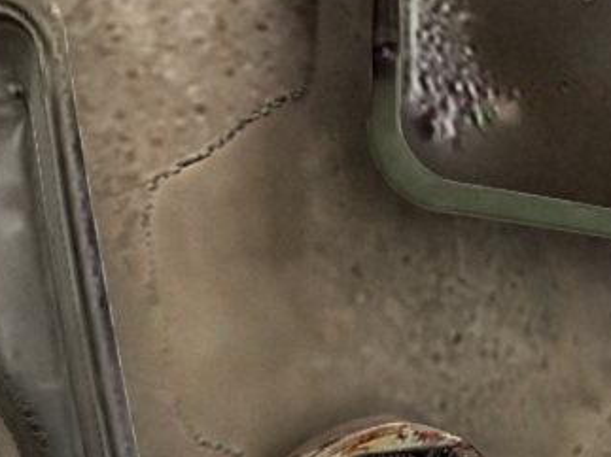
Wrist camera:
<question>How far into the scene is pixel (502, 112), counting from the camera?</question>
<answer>22.8 centimeters</answer>
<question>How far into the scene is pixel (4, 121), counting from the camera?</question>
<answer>20.7 centimeters</answer>
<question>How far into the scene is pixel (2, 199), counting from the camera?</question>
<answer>20.3 centimeters</answer>
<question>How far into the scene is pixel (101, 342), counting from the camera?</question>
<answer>16.4 centimeters</answer>
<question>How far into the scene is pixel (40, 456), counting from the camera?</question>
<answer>18.7 centimeters</answer>
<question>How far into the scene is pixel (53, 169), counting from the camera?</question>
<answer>17.0 centimeters</answer>
